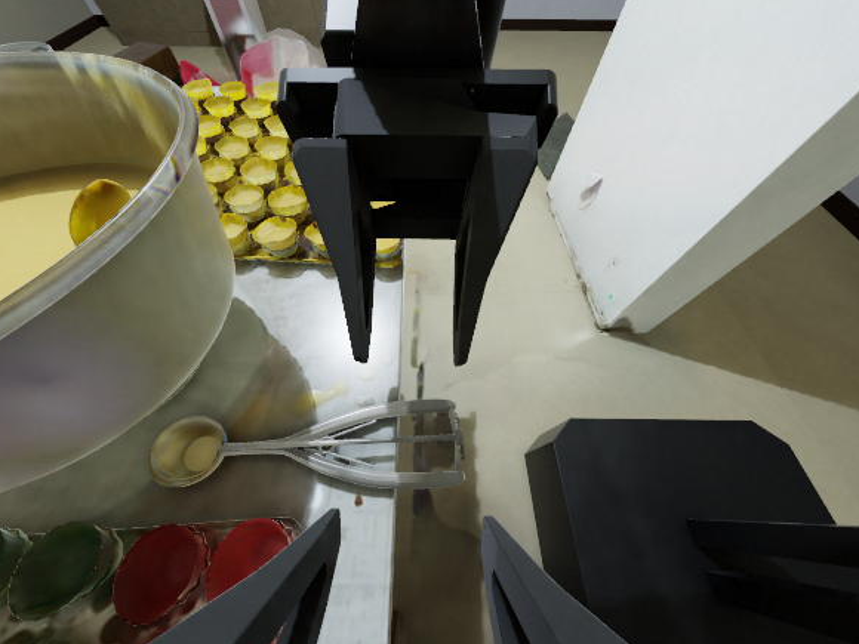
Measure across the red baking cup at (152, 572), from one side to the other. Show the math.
Actual size: about 3.8 cm
Edge pixels: (128, 550), (180, 597)
Size in the image = sqrt((180 - 128)^2 + (597 - 550)^2) = 70 px
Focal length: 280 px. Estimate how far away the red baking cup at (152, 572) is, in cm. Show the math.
Distance = focal length * actual size / size in the image = 280 * 3.8 / 70 = 15.2 cm
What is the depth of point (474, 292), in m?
0.11
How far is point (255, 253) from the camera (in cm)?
29.5
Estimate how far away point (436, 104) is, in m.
0.10
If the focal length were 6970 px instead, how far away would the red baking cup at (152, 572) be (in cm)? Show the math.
Distance = focal length * actual size / size in the image = 6970 * 3.8 / 70 = 378.4 cm
